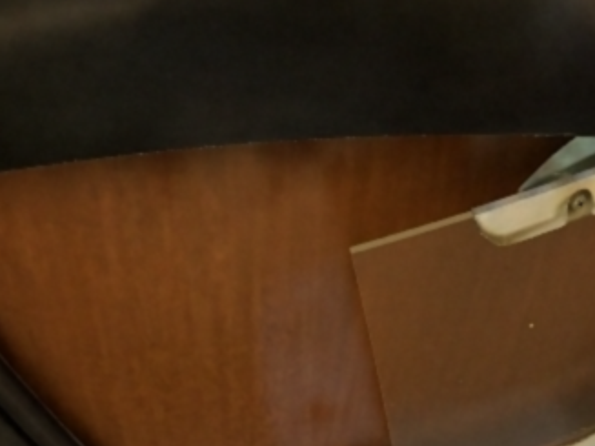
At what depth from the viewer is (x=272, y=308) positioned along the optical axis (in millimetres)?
231

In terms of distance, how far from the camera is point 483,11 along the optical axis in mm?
159

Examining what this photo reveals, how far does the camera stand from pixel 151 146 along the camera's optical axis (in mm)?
172

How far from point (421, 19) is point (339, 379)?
162 mm

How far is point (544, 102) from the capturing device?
0.536 feet

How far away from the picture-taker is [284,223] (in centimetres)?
21.2

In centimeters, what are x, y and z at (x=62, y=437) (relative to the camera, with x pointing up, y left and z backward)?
(-10.5, 10.8, -24.6)

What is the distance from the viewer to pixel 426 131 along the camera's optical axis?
0.559 ft

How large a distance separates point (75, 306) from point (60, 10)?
121mm

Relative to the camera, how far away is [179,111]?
0.171 metres

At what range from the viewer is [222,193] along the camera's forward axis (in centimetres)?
20.3

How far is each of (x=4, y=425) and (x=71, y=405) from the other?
3.4 centimetres

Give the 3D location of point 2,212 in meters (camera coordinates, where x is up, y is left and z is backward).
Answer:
(0.003, 0.110, -0.196)

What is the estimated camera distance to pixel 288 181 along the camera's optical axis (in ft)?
0.670

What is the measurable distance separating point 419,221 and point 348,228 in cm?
2.8

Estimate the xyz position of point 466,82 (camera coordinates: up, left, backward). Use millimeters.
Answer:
(41, -52, -167)

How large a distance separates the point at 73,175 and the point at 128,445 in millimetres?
149
